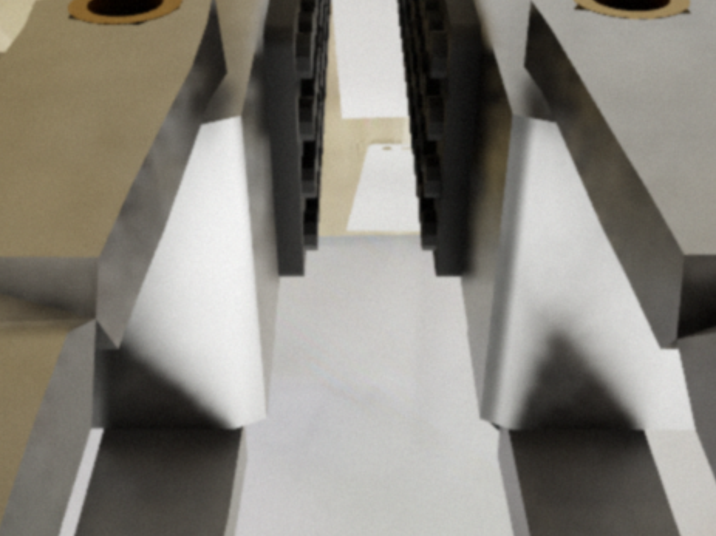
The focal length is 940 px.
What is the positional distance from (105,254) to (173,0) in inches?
0.92

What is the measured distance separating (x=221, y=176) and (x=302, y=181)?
19 mm

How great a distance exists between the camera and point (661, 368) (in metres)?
0.06

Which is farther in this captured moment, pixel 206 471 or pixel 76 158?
pixel 206 471

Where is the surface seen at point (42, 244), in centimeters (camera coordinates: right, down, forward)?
(-1.1, -0.1, 3.1)

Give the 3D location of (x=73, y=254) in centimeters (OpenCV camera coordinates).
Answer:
(-0.9, 0.0, 3.1)

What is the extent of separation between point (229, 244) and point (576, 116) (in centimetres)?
2.1

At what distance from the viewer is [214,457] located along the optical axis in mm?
60

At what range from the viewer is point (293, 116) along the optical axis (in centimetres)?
6.5

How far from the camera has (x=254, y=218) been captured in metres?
0.06

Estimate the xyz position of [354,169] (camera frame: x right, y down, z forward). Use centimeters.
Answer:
(-0.2, -5.1, 49.0)

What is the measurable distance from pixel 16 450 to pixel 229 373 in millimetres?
35

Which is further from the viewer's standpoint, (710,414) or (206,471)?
(206,471)

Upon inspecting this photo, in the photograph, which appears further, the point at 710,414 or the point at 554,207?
the point at 554,207

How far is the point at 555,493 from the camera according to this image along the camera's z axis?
0.189 ft

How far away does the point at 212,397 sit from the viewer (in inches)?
2.35

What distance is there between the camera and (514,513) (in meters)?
0.06

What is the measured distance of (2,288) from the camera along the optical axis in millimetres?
31

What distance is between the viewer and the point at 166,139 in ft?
0.13
